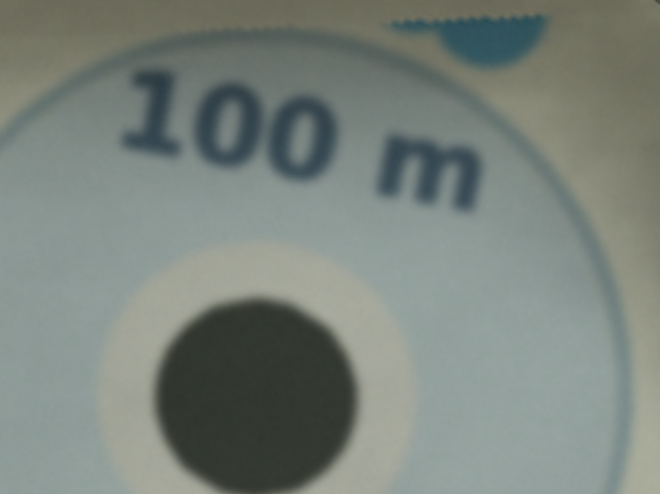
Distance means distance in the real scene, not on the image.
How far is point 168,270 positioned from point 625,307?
2.6cm

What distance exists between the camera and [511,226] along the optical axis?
57 mm

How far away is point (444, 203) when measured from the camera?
0.057 meters

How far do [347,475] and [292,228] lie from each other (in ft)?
0.049

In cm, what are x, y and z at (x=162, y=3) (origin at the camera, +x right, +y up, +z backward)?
(-1.0, 1.4, -5.4)

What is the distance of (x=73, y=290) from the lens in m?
0.056

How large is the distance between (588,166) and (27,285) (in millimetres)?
33

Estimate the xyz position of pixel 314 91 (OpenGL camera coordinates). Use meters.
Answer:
(-0.001, 0.009, -0.055)

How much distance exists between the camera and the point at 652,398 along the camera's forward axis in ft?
0.192

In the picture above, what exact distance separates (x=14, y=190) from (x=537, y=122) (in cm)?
3.1

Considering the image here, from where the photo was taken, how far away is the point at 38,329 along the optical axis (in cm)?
5.6

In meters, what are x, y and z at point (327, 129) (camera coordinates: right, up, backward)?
(0.000, 0.007, -0.056)

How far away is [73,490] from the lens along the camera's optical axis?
0.058m

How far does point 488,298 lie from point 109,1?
0.092 feet

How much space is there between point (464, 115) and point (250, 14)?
0.045 feet

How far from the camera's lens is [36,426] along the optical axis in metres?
0.057

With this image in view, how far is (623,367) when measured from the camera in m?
0.058

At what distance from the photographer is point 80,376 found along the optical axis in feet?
0.186
